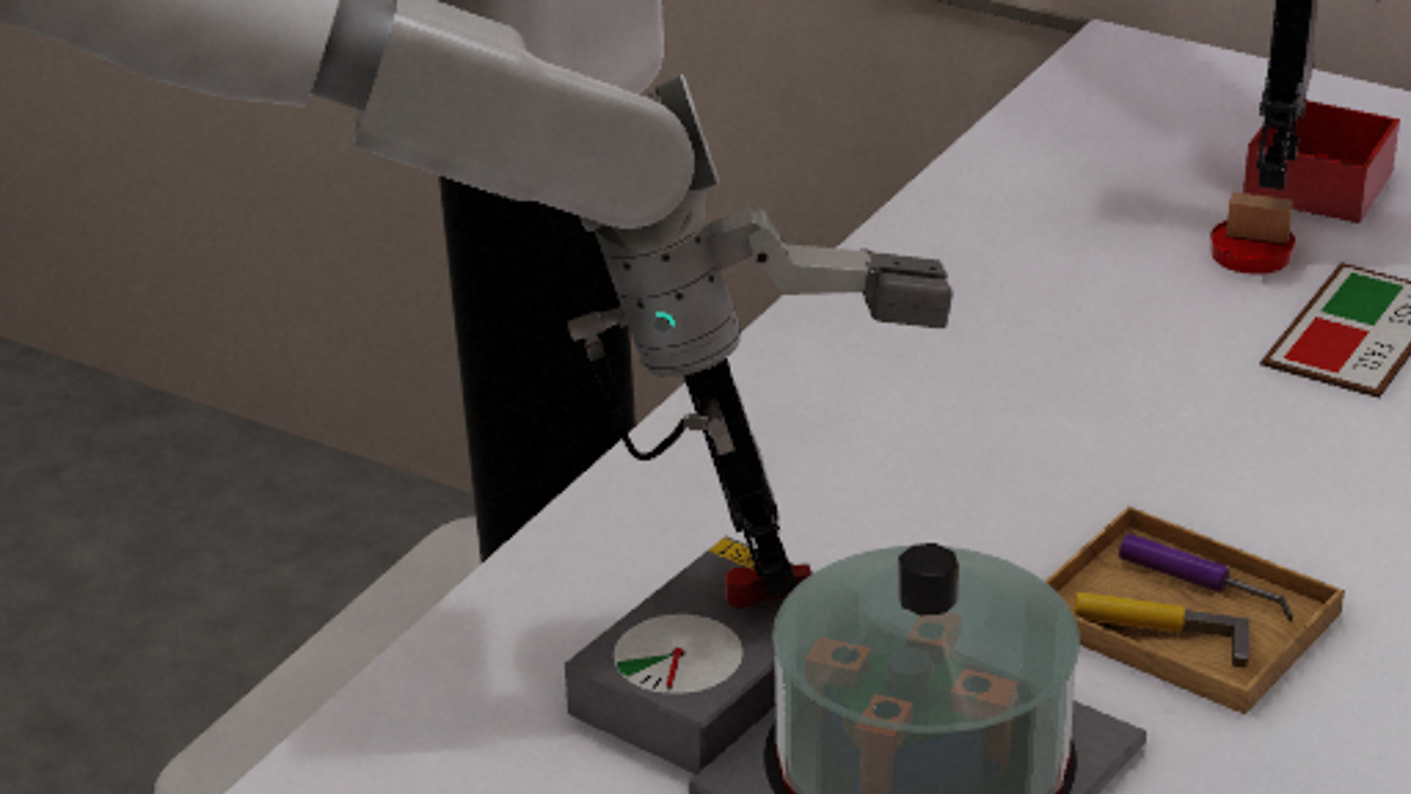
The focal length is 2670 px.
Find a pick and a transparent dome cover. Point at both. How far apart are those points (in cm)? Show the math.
Pick: pixel (1172, 563), depth ≈ 161.0 cm
Transparent dome cover: pixel (927, 731), depth ≈ 135.5 cm
Gap in the image plane ≈ 17.4 cm
Depth gap = 161.0 - 135.5 = 25.5 cm
Distance = √(gap in the image plane² + depth gap²) = √(17.4² + 25.5²) = 30.9 cm
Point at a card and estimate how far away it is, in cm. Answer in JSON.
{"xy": [1357, 334], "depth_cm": 185.6}
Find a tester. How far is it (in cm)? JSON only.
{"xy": [698, 707], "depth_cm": 145.8}
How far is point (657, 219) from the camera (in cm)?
137.5
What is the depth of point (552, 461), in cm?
200.3
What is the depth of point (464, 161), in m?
1.340
